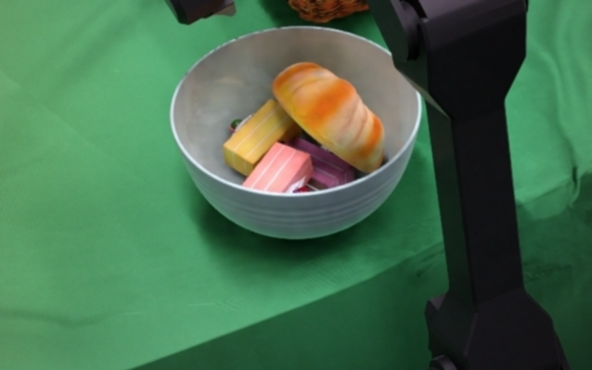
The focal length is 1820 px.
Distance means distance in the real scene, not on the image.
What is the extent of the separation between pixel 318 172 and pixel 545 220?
19.2 cm

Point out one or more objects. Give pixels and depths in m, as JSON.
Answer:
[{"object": "yellow orange bread", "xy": [346, 133], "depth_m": 1.428}]

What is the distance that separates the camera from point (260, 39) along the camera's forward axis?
4.939ft

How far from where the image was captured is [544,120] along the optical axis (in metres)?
1.56

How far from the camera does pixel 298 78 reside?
144.0cm

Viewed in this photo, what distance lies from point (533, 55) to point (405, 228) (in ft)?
0.78

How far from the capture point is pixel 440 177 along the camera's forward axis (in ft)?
3.78

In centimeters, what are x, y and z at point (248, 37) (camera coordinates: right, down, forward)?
(-3.9, -12.1, 150.0)

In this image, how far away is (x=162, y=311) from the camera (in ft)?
4.66

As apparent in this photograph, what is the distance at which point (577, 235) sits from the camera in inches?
59.49

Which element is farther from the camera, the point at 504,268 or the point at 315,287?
the point at 315,287

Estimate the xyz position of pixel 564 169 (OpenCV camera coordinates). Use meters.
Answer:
(0.223, -0.013, 1.513)

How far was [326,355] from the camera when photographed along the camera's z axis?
1.46 m

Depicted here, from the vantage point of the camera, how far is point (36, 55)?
1647 mm

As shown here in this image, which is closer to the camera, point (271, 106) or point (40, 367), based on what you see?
point (40, 367)

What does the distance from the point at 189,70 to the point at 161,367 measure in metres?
0.24

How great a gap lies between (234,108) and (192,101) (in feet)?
0.17

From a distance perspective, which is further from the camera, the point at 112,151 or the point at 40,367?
the point at 112,151
